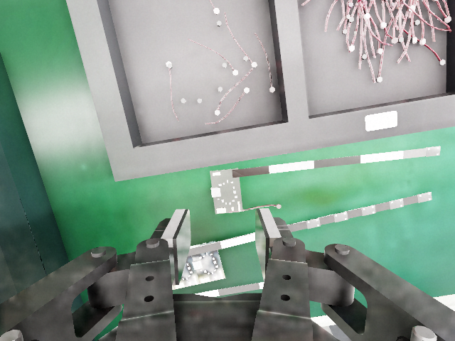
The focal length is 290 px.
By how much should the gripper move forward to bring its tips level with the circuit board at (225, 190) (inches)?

About 3.0 in along the axis.

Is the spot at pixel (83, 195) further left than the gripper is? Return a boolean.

True

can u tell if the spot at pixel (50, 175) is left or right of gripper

Left, no doubt.

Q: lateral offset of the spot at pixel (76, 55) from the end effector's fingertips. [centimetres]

10.5 cm to the left.

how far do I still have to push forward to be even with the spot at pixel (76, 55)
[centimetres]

That'd be 7.8 cm.

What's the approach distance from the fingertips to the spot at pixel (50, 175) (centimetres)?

I'd say 7.9 cm.

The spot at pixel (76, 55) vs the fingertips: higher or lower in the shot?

In the shot, the spot at pixel (76, 55) appears higher than the fingertips.

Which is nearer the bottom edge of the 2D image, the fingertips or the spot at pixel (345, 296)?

The spot at pixel (345, 296) is nearer the bottom of the 2D image than the fingertips.

